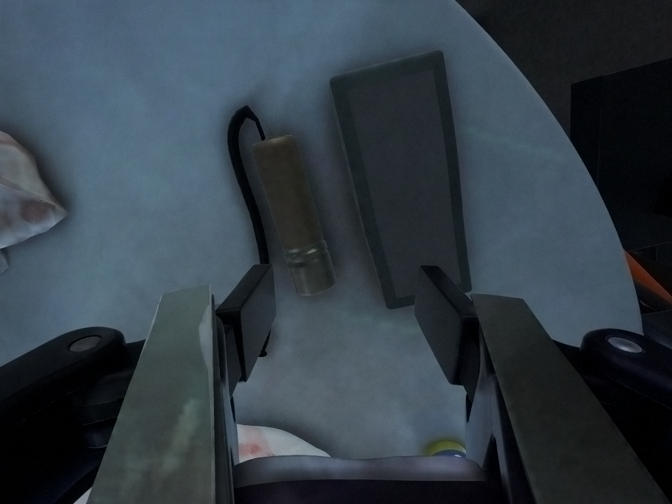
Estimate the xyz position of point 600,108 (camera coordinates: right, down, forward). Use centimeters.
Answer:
(58.6, -31.8, 62.3)

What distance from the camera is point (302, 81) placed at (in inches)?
6.03

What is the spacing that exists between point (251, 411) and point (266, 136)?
208 mm

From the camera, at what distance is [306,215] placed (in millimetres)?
153

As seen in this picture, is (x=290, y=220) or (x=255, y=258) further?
(x=255, y=258)

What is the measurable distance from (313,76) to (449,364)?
0.153 meters

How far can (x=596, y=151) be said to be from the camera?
2.155 ft

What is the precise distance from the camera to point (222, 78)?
152 millimetres

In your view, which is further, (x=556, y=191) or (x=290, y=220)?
(x=556, y=191)

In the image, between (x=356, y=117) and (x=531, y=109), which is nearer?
(x=356, y=117)

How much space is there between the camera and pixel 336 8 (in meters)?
0.143

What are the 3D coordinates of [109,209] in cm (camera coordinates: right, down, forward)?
(-14.0, -2.7, 17.4)

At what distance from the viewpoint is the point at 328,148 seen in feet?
0.538

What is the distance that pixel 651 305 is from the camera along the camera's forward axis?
0.729 ft

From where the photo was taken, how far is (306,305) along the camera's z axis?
0.197 metres

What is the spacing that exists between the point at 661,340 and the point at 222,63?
1.091 ft

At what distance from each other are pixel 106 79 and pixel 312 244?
14.2 cm
